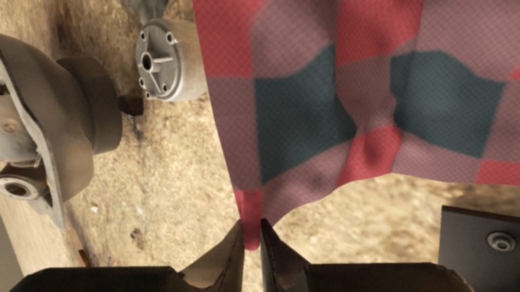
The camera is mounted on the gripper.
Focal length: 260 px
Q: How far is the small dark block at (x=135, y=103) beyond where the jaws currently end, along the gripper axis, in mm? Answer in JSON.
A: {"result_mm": 298}
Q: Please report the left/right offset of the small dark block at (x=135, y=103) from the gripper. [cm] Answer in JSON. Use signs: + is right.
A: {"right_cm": -20.0}
